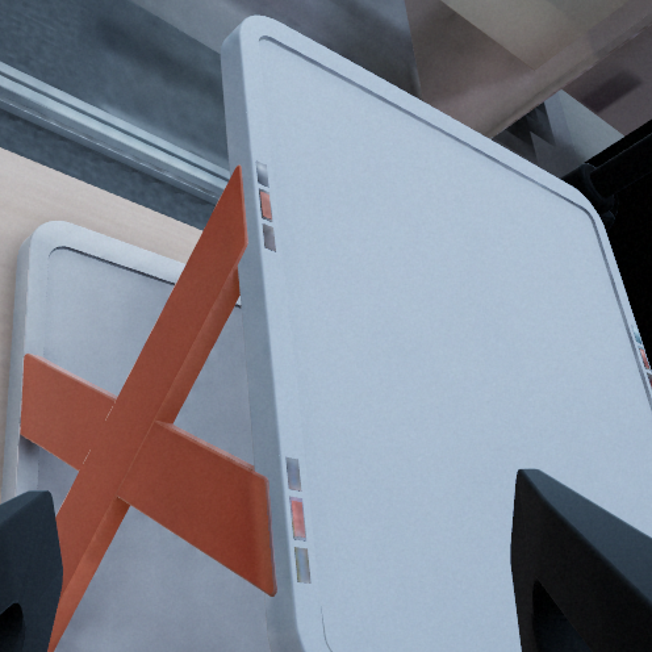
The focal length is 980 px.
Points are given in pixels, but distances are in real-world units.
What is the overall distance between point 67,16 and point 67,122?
0.909ft

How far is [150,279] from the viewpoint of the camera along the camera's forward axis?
0.509 m

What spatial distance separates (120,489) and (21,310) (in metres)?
0.141

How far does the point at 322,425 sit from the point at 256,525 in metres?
0.038

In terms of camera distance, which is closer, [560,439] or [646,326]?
[560,439]

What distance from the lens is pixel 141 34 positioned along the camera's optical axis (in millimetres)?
1762

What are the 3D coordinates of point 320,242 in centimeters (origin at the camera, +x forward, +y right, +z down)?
(34.4, -0.2, -2.9)

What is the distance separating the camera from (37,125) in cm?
149.7

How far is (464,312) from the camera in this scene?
38.7cm

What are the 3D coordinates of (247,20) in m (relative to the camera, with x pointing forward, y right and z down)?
(0.374, -0.030, -0.117)

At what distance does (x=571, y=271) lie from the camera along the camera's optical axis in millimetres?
467

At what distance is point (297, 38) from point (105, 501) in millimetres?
194

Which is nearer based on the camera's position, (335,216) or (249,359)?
(249,359)

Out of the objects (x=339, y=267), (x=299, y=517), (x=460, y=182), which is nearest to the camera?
(x=299, y=517)

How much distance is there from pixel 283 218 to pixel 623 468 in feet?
0.620

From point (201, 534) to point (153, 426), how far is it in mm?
52

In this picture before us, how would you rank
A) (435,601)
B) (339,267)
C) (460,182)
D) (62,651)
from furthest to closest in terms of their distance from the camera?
1. (460,182)
2. (62,651)
3. (339,267)
4. (435,601)

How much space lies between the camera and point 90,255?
19.21 inches

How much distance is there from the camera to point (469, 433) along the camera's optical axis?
13.90 inches

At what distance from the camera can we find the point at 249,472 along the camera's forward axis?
0.292m

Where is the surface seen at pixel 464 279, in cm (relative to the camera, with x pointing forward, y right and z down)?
(39.8, 5.7, -1.9)

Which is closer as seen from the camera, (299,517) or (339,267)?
(299,517)

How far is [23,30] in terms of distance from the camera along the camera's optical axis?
1.564m
